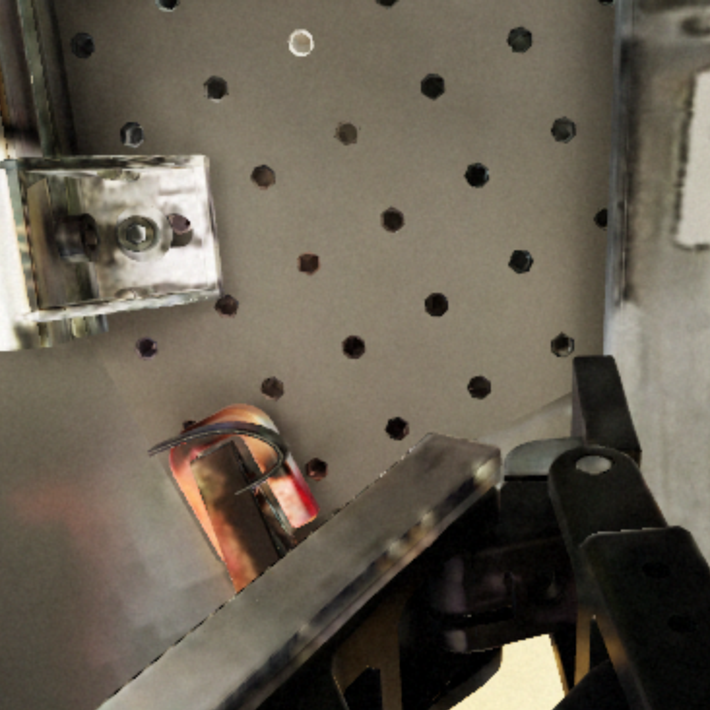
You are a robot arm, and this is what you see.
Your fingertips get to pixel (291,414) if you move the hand 8.9 centimetres to the left, 4.3 centimetres down and 8.5 centimetres forward.
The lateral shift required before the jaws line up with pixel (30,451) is 16.9 centimetres to the left.
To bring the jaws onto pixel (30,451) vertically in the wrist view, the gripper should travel 6.0 centimetres down.
